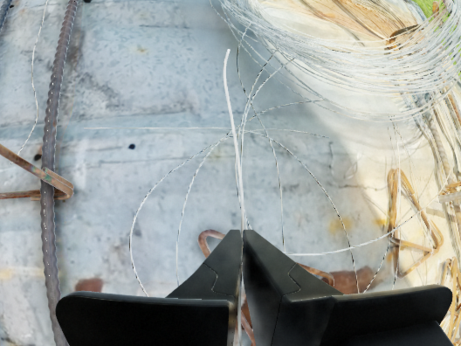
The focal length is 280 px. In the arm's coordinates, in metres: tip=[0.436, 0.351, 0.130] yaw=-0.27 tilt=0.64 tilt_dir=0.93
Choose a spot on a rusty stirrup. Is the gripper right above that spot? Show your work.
Rusty stirrup: pixel (60, 191)
Where the gripper would land: (186, 247)
Gap right in the image ≈ -0.107 m
Gap up in the image ≈ 0.037 m
Image right, in the arm's axes = (cos(yaw), sin(yaw)) = (cos(-0.27), sin(-0.27)) = (0.964, -0.267)
Image up, in the arm's axes = (-sin(yaw), cos(yaw)) = (0.267, 0.964)
Move = gap right · image right + gap up · image up = -0.107 · (0.964, -0.267) + 0.037 · (0.267, 0.964) = (-0.093, 0.064) m
Target = tip + move = (0.436, 0.351) + (-0.093, 0.064) = (0.343, 0.415) m
Distance to move = √((-0.093)² + 0.064²) = 0.113 m
Lined up (within 0.02 m)? 0.113 ≥ 0.02, so no
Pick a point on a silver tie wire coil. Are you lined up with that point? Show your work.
Silver tie wire coil: pixel (270, 29)
Where the gripper would land: (186, 247)
Gap right in the image ≈ 0.062 m
Gap up in the image ≈ 0.209 m
Image right, in the arm's axes = (cos(yaw), sin(yaw)) = (cos(-0.27), sin(-0.27)) = (0.964, -0.267)
Image up, in the arm's axes = (-sin(yaw), cos(yaw)) = (0.267, 0.964)
Move = gap right · image right + gap up · image up = 0.062 · (0.964, -0.267) + 0.209 · (0.267, 0.964) = (0.116, 0.185) m
Target = tip + move = (0.436, 0.351) + (0.116, 0.185) = (0.552, 0.536) m
Distance to move = √(0.116² + 0.185²) = 0.218 m
Lined up (within 0.02 m)? 0.218 ≥ 0.02, so no
